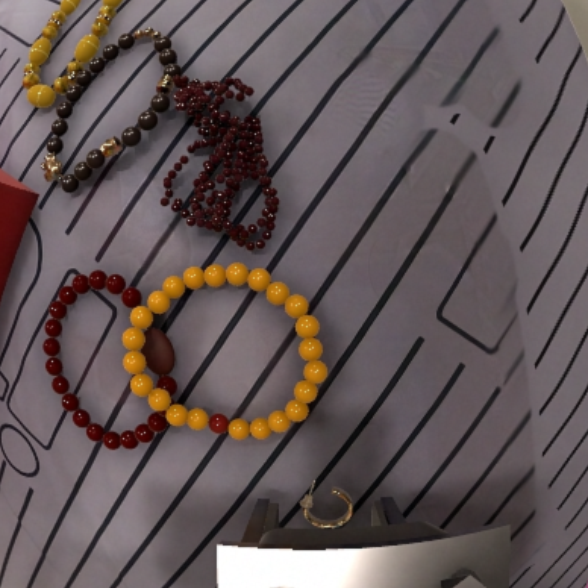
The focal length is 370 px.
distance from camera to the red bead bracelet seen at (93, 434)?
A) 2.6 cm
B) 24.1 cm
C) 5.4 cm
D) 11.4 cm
D
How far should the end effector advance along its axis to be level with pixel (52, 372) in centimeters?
0.7 cm.
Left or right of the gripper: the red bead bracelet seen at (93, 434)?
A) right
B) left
B
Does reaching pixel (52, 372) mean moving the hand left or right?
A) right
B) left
B
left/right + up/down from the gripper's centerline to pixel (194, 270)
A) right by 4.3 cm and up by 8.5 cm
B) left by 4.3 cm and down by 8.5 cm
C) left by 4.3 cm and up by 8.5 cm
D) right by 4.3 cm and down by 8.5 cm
C
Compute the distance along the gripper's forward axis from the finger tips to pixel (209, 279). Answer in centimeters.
0.6 cm.
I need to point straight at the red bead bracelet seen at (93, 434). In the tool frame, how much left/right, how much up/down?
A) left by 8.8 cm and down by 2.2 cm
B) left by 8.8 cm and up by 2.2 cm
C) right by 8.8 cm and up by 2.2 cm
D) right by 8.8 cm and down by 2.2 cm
B
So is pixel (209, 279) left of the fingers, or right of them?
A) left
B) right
A
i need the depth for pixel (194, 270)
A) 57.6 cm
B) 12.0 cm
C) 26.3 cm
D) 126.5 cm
B
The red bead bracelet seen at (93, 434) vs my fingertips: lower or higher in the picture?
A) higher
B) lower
A
